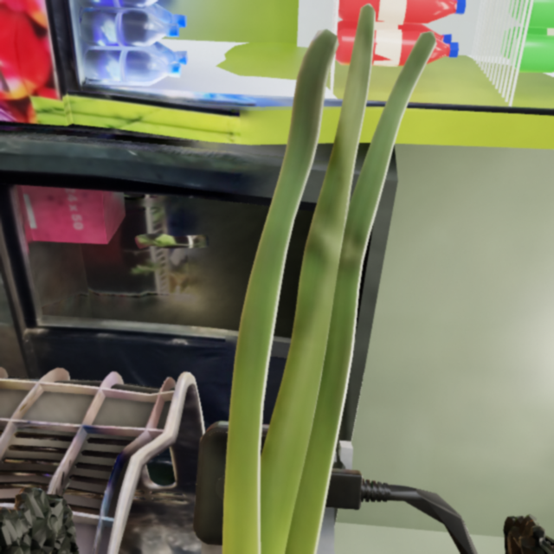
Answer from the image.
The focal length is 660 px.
camera distance: the surface at (252, 497) less than the surface at (12, 470)?
Answer: yes
Which object lies further away from the lens, the surface at (18, 551) or the surface at (279, 215)?
Answer: the surface at (279, 215)
In this picture, how far from the camera is the surface at (210, 511)? Roughly is fine.
Answer: 24 cm
depth from camera for the surface at (312, 512)
Roughly is fine.
Answer: 16 cm
Can you tell how far the surface at (106, 422) is from the camera? Roughly is fine.
Answer: 64 cm
Between the surface at (312, 512) and the surface at (252, 497), what's the distance? Roughly is fine.
Answer: 2 cm
